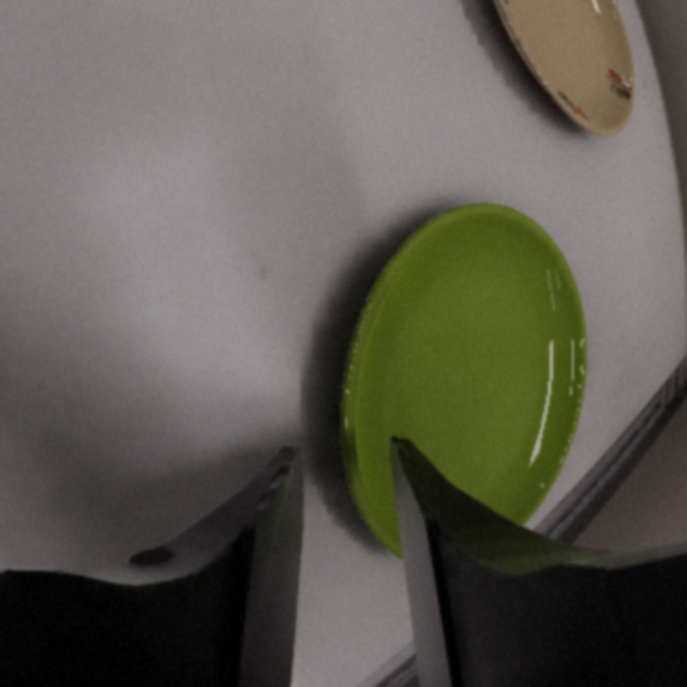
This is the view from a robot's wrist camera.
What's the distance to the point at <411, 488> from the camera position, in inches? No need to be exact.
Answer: Around 4 inches
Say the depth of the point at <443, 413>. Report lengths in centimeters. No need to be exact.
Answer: Around 19 centimeters
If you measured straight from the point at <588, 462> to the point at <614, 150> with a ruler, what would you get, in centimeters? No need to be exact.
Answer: Around 20 centimeters
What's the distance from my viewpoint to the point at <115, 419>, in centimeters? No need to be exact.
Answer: Around 12 centimeters
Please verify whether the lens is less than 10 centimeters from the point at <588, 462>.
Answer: No
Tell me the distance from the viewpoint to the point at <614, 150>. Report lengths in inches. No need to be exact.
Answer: Around 11 inches
